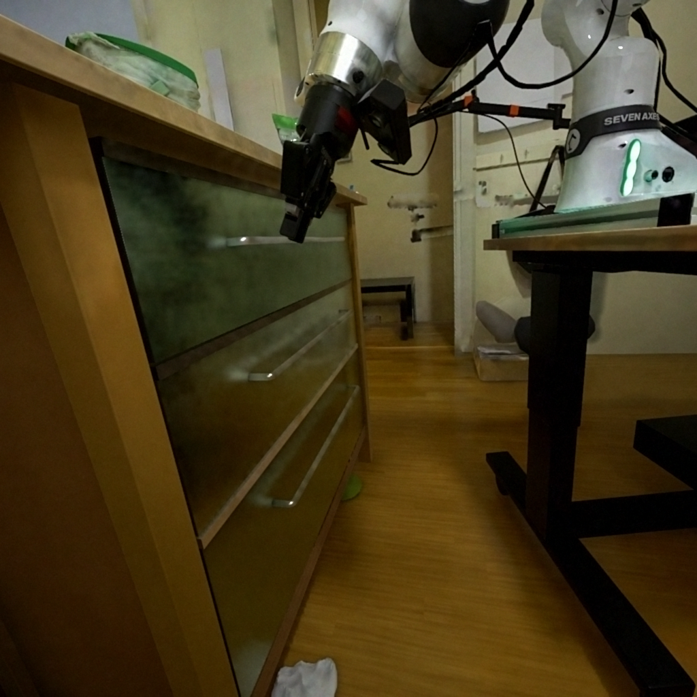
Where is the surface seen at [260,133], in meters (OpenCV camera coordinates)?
(-0.471, -1.149, 1.872)

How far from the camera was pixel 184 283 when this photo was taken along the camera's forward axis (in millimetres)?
378

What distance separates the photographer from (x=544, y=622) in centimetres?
70.3

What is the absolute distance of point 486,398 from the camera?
1671mm

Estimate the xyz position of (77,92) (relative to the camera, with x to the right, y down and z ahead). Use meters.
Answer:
(-0.185, -0.175, 0.239)

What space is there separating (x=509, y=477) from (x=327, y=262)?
76.0 centimetres

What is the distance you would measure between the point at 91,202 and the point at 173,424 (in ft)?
0.71

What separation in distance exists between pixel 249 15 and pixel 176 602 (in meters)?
2.35

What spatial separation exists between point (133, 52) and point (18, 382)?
0.61m

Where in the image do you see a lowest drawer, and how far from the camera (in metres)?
[270, 521], 0.564 metres

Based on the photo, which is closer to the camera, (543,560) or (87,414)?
(87,414)

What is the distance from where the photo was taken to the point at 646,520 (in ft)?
2.48

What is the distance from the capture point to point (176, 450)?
0.37 m

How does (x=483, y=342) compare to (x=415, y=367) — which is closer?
(x=483, y=342)

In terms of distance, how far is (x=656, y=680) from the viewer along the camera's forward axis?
0.51 meters

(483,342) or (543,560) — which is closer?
(543,560)

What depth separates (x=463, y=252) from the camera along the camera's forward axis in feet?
6.82

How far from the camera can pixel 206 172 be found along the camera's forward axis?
412mm
